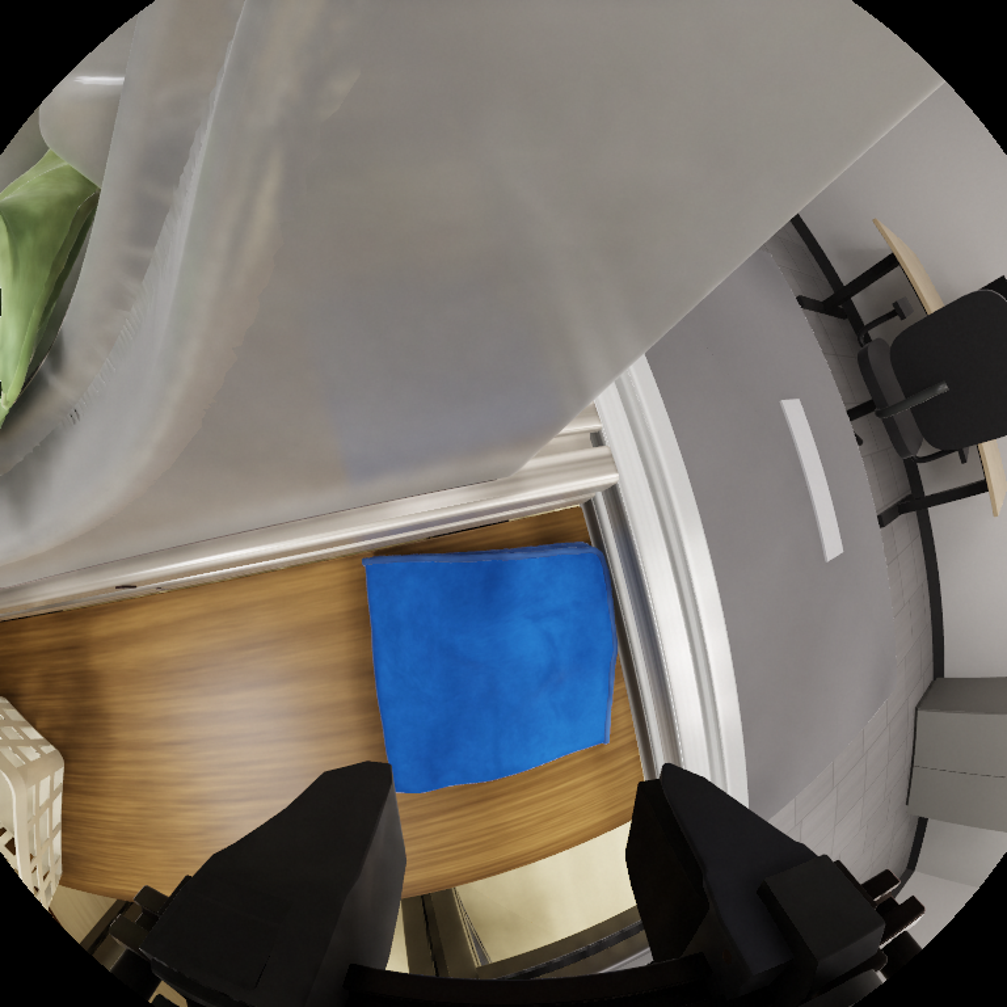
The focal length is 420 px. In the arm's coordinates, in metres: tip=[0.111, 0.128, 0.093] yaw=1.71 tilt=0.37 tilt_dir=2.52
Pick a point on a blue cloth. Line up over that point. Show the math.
Blue cloth: at (535, 623)
Going straight down, the gripper lands at: (444, 686)
Error right in the image ≈ 0.040 m
Error up in the image ≈ 0.025 m
Image right, in the arm's axes = (cos(yaw), sin(yaw)) = (cos(1.71), sin(1.71)) = (-0.139, 0.990)
Image up, in the arm's axes = (-sin(yaw), cos(yaw)) = (-0.990, -0.139)
Move = error right · image right + error up · image up = 0.040 · (-0.139, 0.990) + 0.025 · (-0.990, -0.139) = (-0.030, 0.036) m
Goal = tip + move = (0.111, 0.128) + (-0.030, 0.036) = (0.081, 0.164) m
Length of the move = √((-0.030)² + 0.036²) = 0.047 m
Lined up before the move (within 0.02 m)? 0.047 ≥ 0.02, so no
